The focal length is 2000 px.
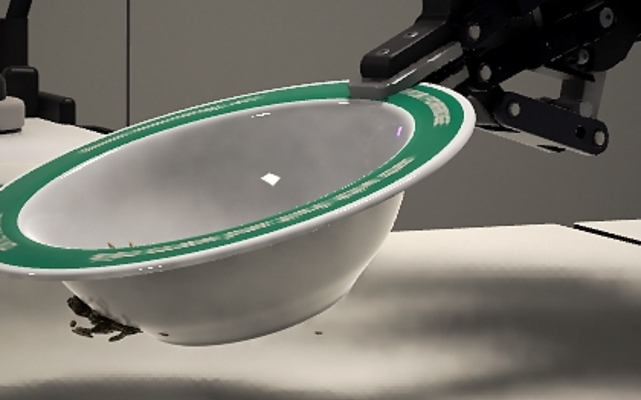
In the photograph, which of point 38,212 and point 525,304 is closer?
point 38,212

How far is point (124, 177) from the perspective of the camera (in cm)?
68.5

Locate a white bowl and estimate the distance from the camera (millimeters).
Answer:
(316, 165), 684 millimeters

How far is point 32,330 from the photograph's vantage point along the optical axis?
2.559 feet

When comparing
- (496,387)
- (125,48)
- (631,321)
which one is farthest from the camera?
(125,48)

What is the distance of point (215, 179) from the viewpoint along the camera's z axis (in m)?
0.693

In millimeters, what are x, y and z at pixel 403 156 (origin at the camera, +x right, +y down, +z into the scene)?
(25, -13, 597)

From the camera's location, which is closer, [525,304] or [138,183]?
[138,183]

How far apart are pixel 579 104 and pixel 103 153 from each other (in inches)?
6.87

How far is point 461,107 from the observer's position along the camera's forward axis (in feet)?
2.076

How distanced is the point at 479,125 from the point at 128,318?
0.173m

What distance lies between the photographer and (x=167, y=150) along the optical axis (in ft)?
2.271

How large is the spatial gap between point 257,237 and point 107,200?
0.132 meters

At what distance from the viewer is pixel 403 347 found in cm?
75.9

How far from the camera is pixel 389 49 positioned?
0.675m

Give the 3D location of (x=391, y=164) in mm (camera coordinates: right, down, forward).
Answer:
(21, -11, 592)

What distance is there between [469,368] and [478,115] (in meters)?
0.093

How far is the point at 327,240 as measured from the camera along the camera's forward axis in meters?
0.591
